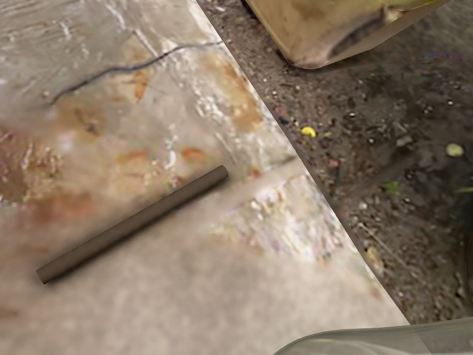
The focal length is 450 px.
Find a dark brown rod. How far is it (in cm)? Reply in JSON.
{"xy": [202, 185], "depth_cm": 30.8}
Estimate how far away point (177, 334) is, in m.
0.277
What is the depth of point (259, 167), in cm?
33.9
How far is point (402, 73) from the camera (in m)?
0.534
